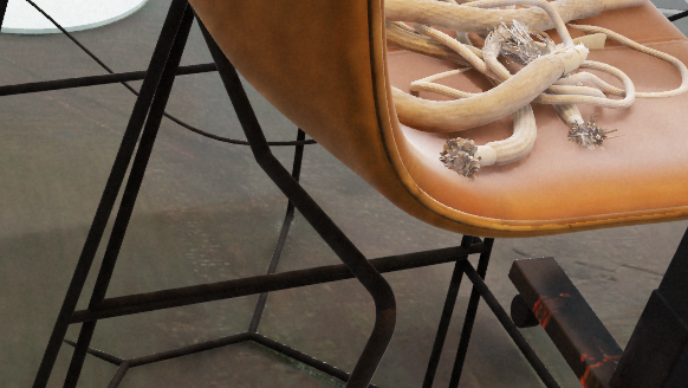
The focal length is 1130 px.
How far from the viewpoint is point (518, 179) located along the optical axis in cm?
62.4

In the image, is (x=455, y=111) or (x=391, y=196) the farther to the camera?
(x=455, y=111)

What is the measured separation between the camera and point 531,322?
65.04 inches

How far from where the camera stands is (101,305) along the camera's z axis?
108.2 centimetres

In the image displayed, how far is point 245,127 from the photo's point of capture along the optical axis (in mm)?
796

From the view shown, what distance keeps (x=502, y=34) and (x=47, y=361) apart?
574 mm

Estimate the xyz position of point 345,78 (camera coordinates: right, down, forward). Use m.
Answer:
(0.001, -0.052, 0.514)

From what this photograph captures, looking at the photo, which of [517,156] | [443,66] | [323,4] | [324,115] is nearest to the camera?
[323,4]

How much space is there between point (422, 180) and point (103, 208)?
512mm

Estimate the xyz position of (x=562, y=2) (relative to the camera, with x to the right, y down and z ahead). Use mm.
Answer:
(165, -144, 842)

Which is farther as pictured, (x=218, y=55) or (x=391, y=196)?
(x=218, y=55)

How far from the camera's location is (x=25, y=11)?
81.83 inches

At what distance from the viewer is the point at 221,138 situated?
1.749m

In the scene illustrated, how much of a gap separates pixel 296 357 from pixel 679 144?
88.9 centimetres

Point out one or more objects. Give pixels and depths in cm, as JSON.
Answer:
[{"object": "thick cream rope", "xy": [534, 77], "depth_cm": 68.6}, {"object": "tan chair", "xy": [116, 232], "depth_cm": 104.2}, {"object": "medium cream rope", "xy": [463, 157], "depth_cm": 59.8}]

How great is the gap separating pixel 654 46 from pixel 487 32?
17.2cm

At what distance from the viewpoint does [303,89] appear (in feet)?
1.825

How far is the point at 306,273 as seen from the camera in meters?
1.184
